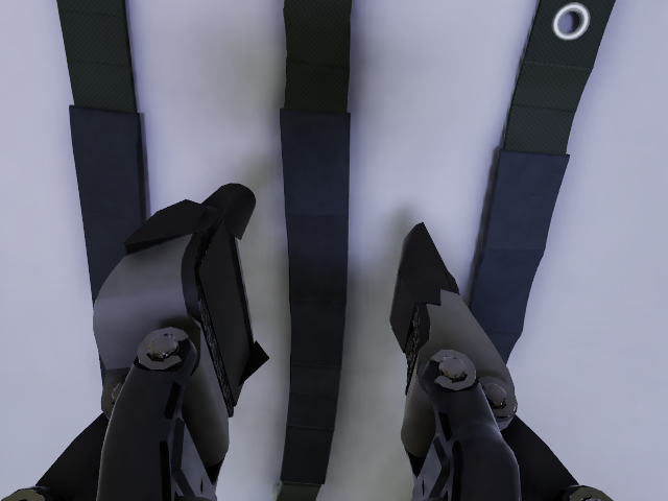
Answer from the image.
The point at 207,409 closer than the black dog collar at 316,376? True or false?
true

From this vantage point, how far off is the point at 495,127, in millimeters?
143

How much larger is the depth of the point at 32,483 than that of the point at 186,164, in millimeters?
81

Which one's further back, the point at 16,119 or the point at 581,344?
point at 581,344

Check whether the distance from the camera to the point at 373,94 exceeds 300 mm. True or false?
false

How long would a straight line from the black dog collar at 316,376 to the point at 207,409 be, in millimeters?
98

